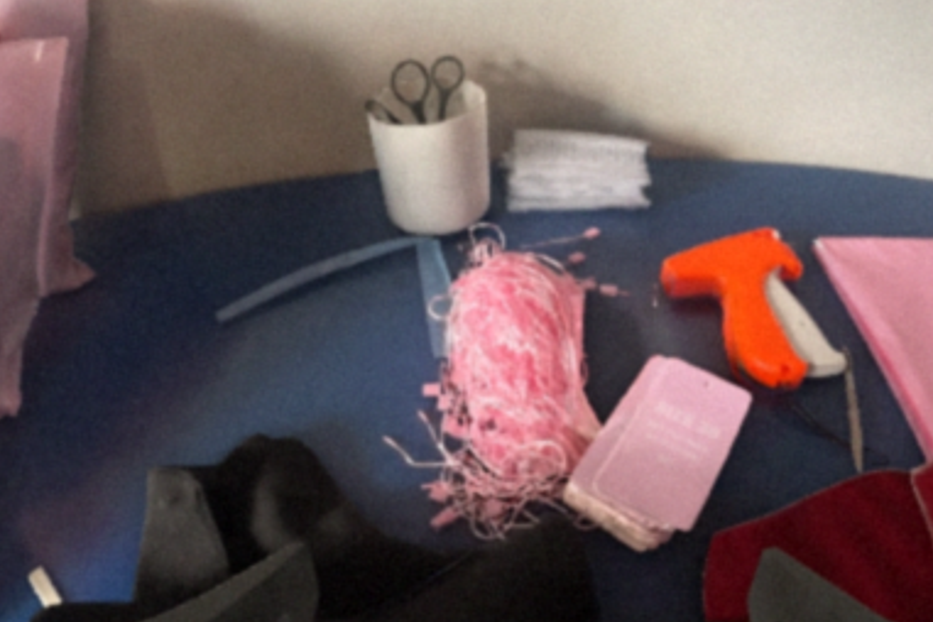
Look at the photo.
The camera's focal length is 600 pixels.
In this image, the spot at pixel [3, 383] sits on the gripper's left.
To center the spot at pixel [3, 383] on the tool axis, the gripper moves 364 mm left and 56 mm down.
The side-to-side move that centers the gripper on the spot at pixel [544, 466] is 3 mm right.
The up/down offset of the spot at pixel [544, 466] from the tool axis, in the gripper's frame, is 79 mm down.
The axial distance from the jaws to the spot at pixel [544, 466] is 157 mm.
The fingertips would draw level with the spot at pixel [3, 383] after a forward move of 177 mm.
